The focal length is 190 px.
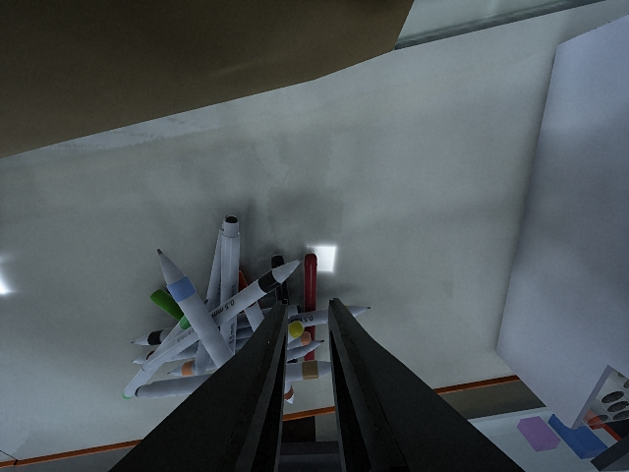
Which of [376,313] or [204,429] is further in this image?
[376,313]

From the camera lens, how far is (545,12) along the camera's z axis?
100 millimetres

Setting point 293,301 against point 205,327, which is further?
point 293,301

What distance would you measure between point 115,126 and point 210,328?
0.103m

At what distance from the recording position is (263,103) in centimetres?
10.3

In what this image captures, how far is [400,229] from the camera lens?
0.446 feet

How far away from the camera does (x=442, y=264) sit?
14.9cm

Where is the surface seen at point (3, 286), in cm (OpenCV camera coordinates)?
(-22.4, 3.6, 13.9)

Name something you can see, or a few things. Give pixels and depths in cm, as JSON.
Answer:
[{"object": "pen", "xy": [309, 265], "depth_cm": 13.3}]

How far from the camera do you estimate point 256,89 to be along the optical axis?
70 millimetres

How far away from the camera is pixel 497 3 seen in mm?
90

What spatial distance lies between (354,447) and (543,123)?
0.610ft

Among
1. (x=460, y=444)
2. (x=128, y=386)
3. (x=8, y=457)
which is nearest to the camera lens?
(x=460, y=444)

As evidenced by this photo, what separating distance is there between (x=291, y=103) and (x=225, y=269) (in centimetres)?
9.9

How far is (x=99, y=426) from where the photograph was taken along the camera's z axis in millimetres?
213

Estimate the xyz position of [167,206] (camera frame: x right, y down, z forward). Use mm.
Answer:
(-93, -18, 122)

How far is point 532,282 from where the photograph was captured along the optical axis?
0.140m
